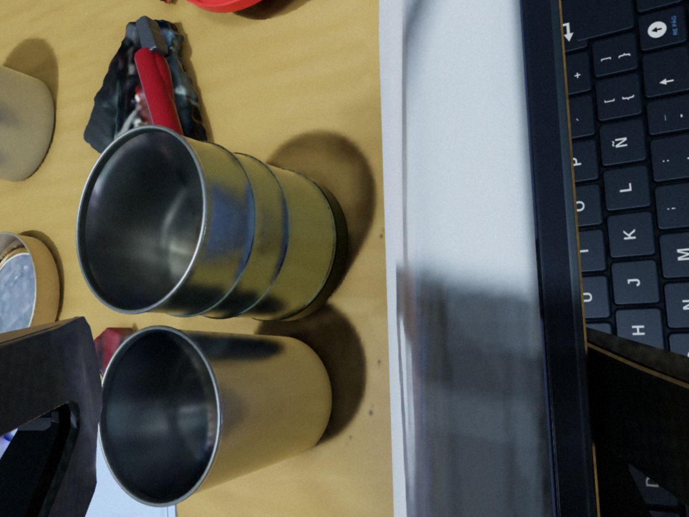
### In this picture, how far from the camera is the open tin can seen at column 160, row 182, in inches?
approx. 11.4 inches

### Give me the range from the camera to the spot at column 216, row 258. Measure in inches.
approx. 9.2 inches

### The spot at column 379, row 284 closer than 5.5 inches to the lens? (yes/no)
no

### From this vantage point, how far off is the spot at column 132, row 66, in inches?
approx. 15.2 inches

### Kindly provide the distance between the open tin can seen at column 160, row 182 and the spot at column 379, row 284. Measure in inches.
approx. 4.6 inches

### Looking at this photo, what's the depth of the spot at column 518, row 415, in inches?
approx. 2.3 inches

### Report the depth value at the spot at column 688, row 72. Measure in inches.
approx. 8.5 inches

